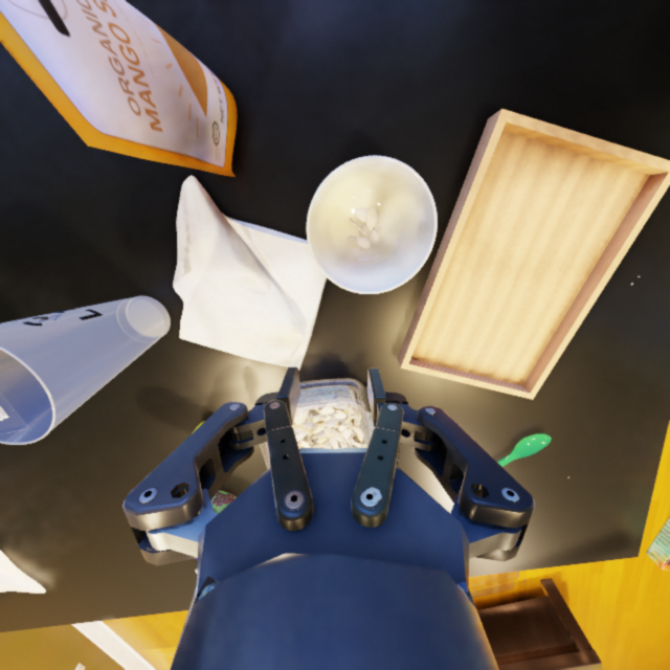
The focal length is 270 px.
Should the TCP slide left or right to align with the translucent cup @ (109, 341)? Left.
Is the folded napkin @ (251, 298) further left than the gripper is? Yes or no? Yes.
Right or left: which way to slide the gripper toward the wooden tray wall @ (648, 168)? Right.
How far ahead of the fingertips, in the direction they point, is the folded napkin @ (251, 298)? Round it. 16 cm.
Along the gripper's axis, how far is the wooden tray wall @ (648, 168) ahead of the jaws? Round it. 13 cm.
State the up/down offset of the folded napkin @ (251, 298) from the gripper's pointing line in the gripper's own frame. Round it. Up by 2 cm.
Q: Based on the wrist camera image, which vertical direction must the end effector shift to point directly at the dried mango bag @ (113, 91)? Up.
